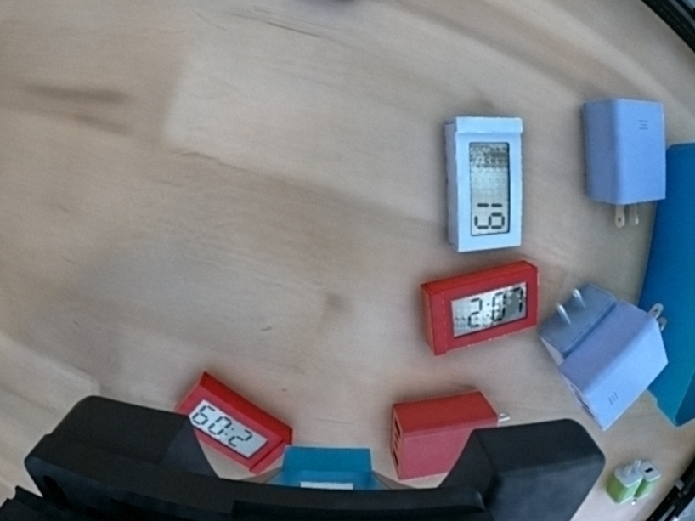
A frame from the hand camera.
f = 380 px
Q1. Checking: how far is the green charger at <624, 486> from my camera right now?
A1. It's roughly 24.3 centimetres from the lens.

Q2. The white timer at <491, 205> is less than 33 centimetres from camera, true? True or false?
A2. true

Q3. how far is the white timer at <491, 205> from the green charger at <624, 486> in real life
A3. It comes to 31.7 centimetres.

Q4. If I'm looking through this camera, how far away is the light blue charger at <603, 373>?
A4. Close to 14.8 centimetres.

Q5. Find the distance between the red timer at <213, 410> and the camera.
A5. 17.8 centimetres or so.

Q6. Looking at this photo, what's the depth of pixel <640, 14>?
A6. Roughly 15.5 centimetres from the viewpoint.

